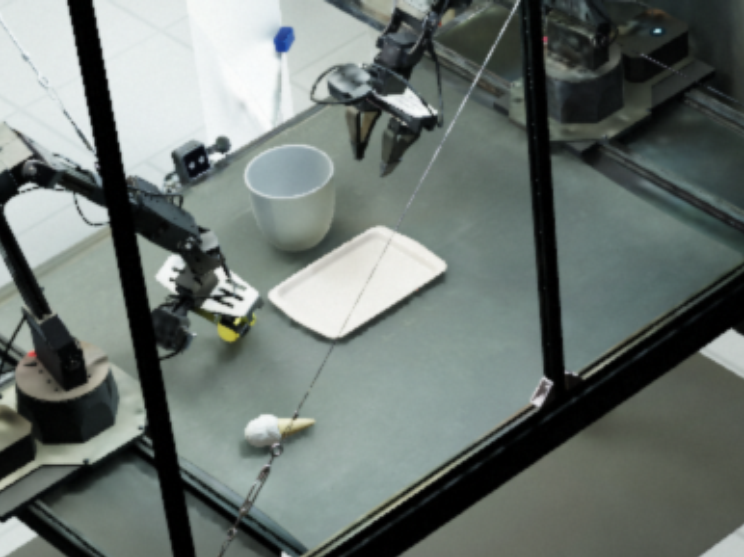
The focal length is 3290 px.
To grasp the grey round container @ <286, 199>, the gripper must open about 12 centimeters.
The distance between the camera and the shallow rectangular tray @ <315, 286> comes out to 452 centimeters.
